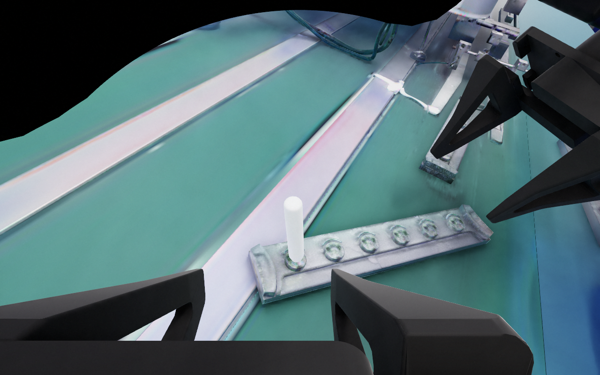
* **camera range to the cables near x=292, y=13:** 52.8cm
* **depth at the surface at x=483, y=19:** 53.3cm
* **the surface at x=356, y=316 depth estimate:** 7.8cm
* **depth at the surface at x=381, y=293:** 7.3cm
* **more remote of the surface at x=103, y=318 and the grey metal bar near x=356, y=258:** the grey metal bar near x=356, y=258
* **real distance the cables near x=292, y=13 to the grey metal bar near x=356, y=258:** 44.9cm
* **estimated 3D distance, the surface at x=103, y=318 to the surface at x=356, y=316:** 5.6cm
